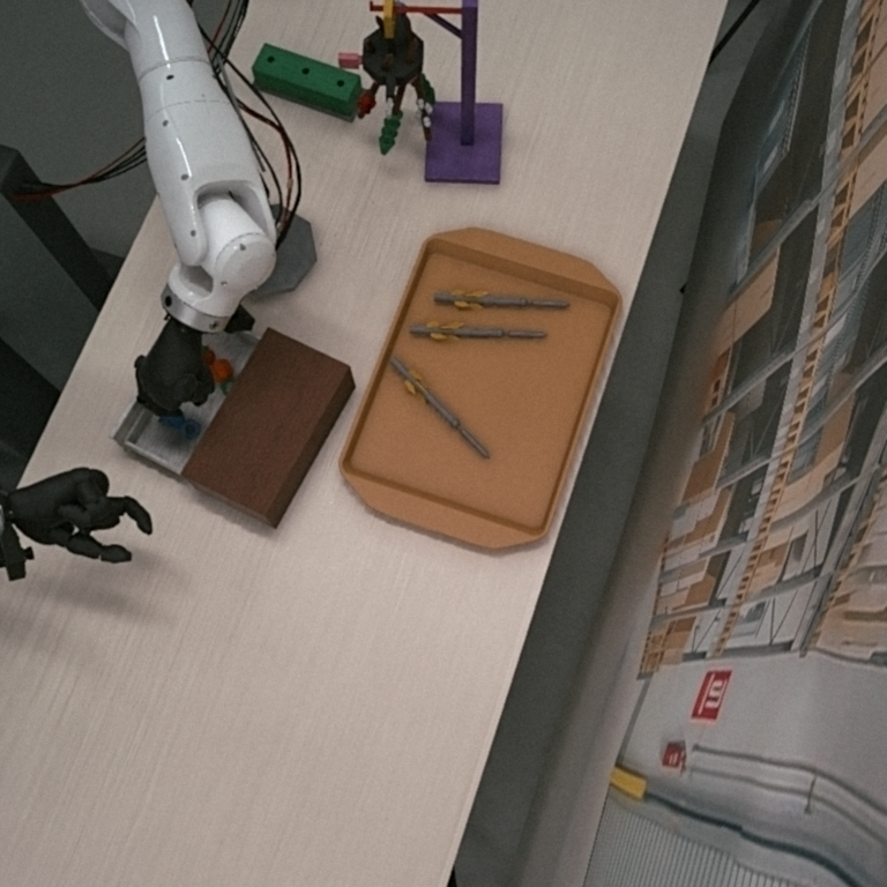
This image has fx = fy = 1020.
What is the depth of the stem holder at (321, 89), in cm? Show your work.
Physical size ≈ 6.8 cm
Opposite edges: (300, 104), (315, 60)
Size in pixels = √((315 - 300)² + (104 - 60)²) = 46 px
Depth = focal length × physical size / size in pixels = 1020 × 6.8 / 46 = 150.8 cm
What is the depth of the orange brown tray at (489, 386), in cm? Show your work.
Physical size ≈ 43.1 cm
Opposite edges: (432, 531), (528, 241)
Size in pixels = √((528 - 432)² + (531 - 241)²) = 305 px
Depth = focal length × physical size / size in pixels = 1020 × 43.1 / 305 = 144.1 cm
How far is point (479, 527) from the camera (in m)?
1.309
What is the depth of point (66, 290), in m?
1.670
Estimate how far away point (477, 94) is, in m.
1.527
